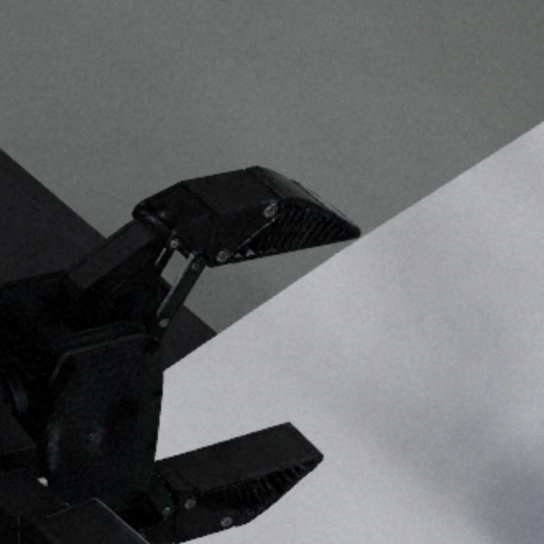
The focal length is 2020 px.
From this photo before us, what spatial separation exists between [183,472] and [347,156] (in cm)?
152.5

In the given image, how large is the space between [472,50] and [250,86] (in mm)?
280

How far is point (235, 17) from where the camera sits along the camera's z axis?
246.0 centimetres

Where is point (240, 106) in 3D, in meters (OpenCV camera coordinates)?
(-0.036, -0.194, 2.362)

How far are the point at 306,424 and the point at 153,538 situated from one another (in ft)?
1.066

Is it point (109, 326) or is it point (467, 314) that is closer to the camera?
point (109, 326)

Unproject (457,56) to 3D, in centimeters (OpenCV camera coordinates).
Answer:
(22.4, -26.0, 243.7)

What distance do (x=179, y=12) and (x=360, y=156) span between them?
31.4 cm

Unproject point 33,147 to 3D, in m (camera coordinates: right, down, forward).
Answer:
(-0.270, -0.142, 2.301)

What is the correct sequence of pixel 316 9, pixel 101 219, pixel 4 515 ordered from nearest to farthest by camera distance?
1. pixel 4 515
2. pixel 101 219
3. pixel 316 9

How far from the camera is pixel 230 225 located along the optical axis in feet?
2.434

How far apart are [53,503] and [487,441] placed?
487 mm

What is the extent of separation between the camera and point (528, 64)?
243.5 centimetres

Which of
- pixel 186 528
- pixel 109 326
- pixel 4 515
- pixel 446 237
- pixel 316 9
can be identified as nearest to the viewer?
pixel 4 515

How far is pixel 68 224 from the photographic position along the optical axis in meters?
1.898

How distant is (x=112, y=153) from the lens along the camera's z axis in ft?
7.551

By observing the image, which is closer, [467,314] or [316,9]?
[467,314]

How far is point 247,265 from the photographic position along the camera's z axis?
2.205 m

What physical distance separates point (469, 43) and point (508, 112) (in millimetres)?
122

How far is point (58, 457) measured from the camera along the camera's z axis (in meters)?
0.733

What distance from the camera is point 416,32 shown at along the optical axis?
2461 mm

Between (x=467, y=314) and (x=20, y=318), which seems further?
(x=467, y=314)

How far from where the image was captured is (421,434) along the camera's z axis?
1.121m
